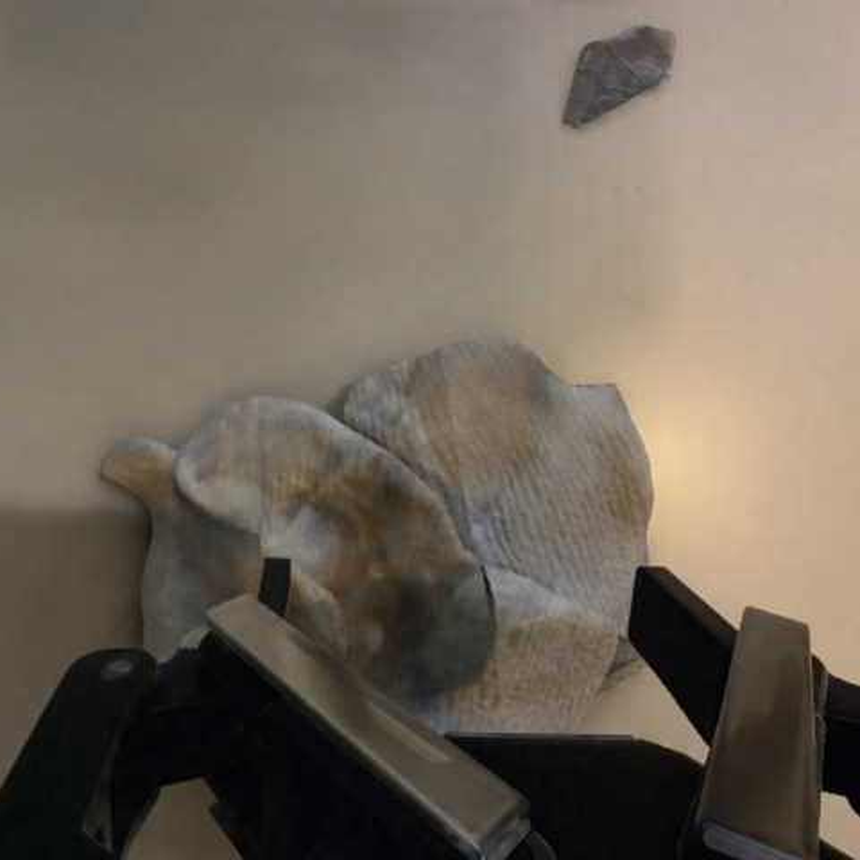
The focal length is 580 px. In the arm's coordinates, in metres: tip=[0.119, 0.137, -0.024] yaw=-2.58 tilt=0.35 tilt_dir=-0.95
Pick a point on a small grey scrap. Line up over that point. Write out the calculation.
Small grey scrap: at (617, 63)
Spot straight below the gripper: (435, 553)
Offset right in the picture ≈ 0.097 m
Offset up in the picture ≈ 0.248 m
Picture right, in the arm's axes = (cos(yaw), sin(yaw)) = (cos(-2.58), sin(-2.58)) = (-0.846, -0.533)
Picture up, in the arm's axes = (-sin(yaw), cos(yaw)) = (0.533, -0.846)
Move = offset right · picture right + offset up · picture up = 0.097 · (-0.846, -0.533) + 0.248 · (0.533, -0.846) = (0.050, -0.262) m
Goal = tip + move = (0.119, 0.137) + (0.050, -0.262) = (0.169, -0.125) m
Length of the move = √(0.050² + (-0.262)²) = 0.267 m
Lined up before moving (within 0.02 m)? 0.267 ≥ 0.02, so no
